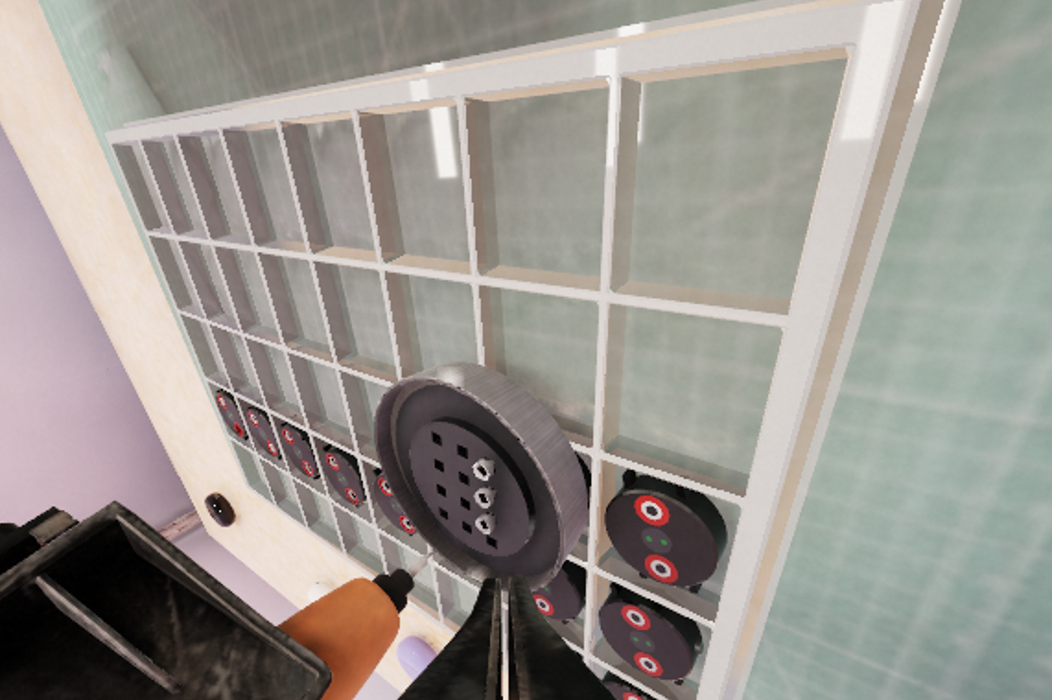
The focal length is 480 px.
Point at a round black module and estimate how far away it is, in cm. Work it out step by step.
Pixel: (656, 522)
Opposite edges: (606, 513), (723, 552)
Size in pixels = √((723 − 606)² + (552 − 513)²) = 123 px
Actual size ≈ 4.5 cm
Depth = focal length × actual size / size in pixels = 480 × 4.5 / 123 = 17.6 cm
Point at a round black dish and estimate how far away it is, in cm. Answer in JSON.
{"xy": [561, 468], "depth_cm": 18.3}
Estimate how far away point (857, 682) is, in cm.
17.9
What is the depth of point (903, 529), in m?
0.147
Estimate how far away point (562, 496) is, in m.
0.182
